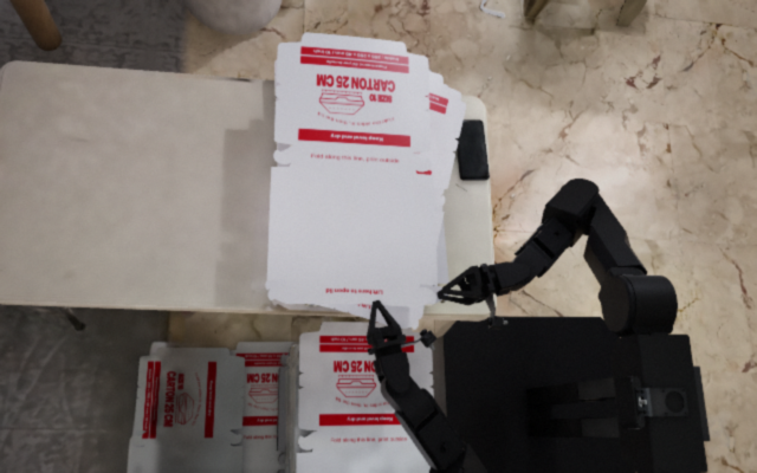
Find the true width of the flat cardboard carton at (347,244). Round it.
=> About 0.3 metres across.
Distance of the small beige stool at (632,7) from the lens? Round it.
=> Depth: 2.9 metres.
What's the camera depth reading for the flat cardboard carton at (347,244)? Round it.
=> The depth is 1.5 metres.
